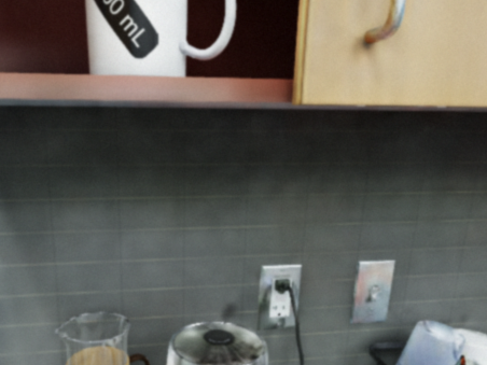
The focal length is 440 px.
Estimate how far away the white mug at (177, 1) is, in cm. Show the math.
Actual span ≈ 12.1 cm
Edges: (85, 1), (235, 1)
Span in pixels = 235 − 85 = 150 px
Distance from the camera = focal length × actual span ÷ span in pixels = 440 × 12.1 ÷ 150 = 35.5 cm
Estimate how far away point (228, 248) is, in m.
0.693
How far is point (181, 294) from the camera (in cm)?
70.2
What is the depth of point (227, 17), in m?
0.357
